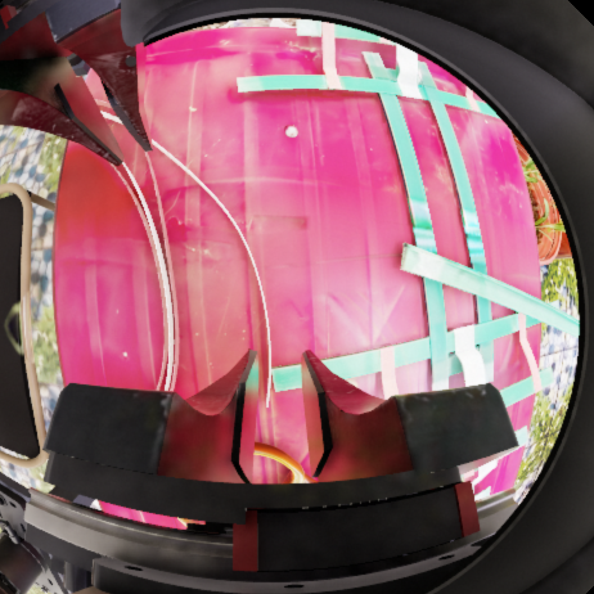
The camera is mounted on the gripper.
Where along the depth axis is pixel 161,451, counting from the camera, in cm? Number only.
2.9
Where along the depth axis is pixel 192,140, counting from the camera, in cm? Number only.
17.3
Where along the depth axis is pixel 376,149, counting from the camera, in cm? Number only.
19.4
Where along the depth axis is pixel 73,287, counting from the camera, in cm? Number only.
16.2
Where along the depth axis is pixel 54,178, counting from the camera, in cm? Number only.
59.8
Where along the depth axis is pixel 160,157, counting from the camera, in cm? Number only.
17.0
